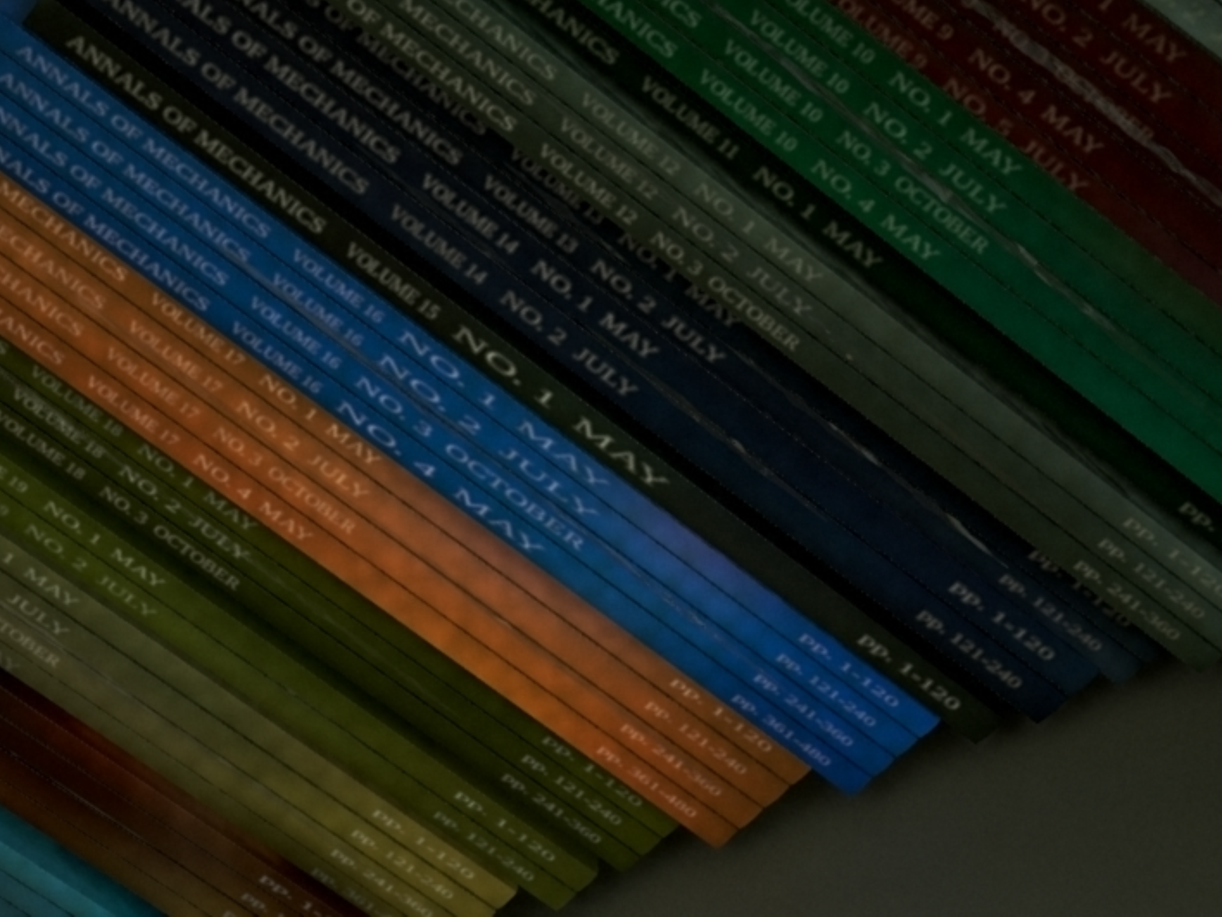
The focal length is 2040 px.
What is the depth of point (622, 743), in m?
0.410
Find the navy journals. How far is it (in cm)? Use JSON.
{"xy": [218, 30], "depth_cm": 34.9}
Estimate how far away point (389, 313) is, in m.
0.370
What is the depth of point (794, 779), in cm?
40.9
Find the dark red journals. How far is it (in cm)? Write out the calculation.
Position in the image: (993, 88)
Edge pixels: (1002, 137), (1052, 73)
Size in the image = √((1052 - 1002)² + (137 - 73)²) = 81 px
Actual size ≈ 1.3 cm
Distance from the camera = focal length · actual size / size in the image = 2040 · 1.3 / 81 = 32.7 cm
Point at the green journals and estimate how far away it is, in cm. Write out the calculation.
Position in the image: (1169, 301)
Edge pixels: (878, 234), (972, 114)
Size in the image = √((972 - 878)² + (234 - 114)²) = 152 px
Actual size ≈ 2.6 cm
Distance from the camera = focal length · actual size / size in the image = 2040 · 2.6 / 152 = 34.9 cm
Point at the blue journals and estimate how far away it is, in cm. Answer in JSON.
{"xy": [76, 154], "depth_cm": 36.1}
